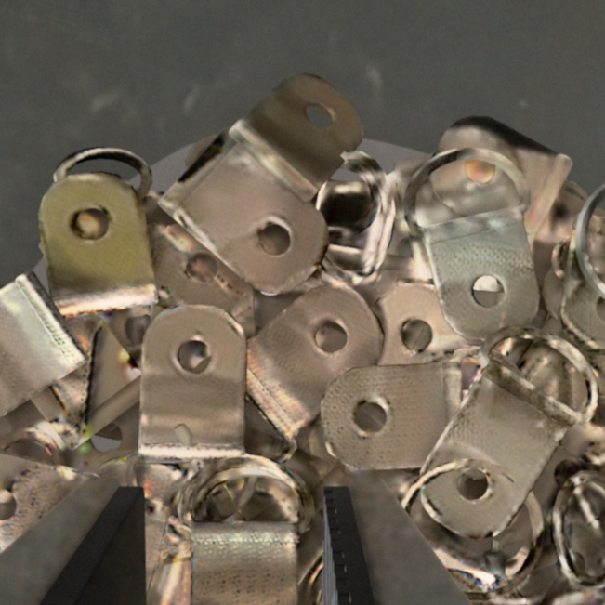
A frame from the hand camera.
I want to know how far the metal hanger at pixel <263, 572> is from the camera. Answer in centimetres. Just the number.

14.6

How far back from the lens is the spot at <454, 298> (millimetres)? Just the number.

155

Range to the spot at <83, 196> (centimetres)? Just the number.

15.1

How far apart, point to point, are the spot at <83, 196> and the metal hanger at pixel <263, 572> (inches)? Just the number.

2.2

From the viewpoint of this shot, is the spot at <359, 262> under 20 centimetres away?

yep

